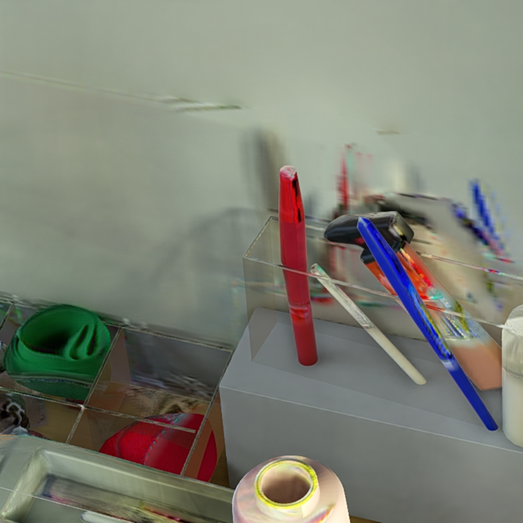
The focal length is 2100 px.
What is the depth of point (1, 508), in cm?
97.1
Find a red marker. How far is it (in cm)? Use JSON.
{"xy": [288, 233], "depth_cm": 118.6}
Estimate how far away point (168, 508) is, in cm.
99.4
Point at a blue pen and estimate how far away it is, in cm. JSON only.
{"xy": [412, 305], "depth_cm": 117.8}
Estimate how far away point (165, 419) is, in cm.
132.6
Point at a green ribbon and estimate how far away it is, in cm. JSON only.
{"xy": [61, 336], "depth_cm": 136.9}
